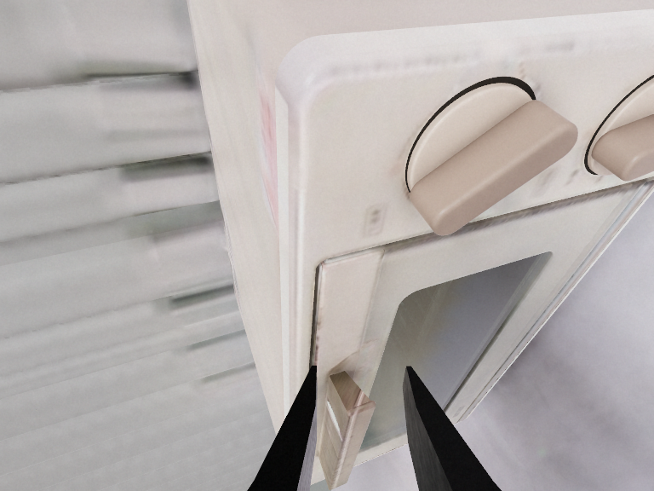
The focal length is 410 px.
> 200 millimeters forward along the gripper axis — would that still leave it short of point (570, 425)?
No.
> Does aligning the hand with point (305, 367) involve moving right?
No.
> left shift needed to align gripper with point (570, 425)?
No.
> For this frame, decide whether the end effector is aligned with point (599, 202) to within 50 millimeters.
No.
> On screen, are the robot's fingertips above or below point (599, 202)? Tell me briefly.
The robot's fingertips appear below point (599, 202) in the 2D image.
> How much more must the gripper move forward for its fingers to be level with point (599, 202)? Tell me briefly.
The axial distance from the jaws to point (599, 202) is 78 millimeters.
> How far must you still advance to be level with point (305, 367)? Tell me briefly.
Along the gripper's pointing direction, point (305, 367) lies ahead of the fingertips by 39 millimeters.
